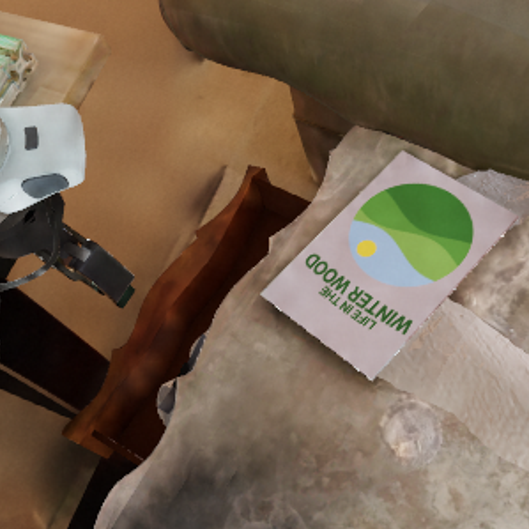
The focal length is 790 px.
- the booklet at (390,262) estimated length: 9 in.
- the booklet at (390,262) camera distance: 32 in.
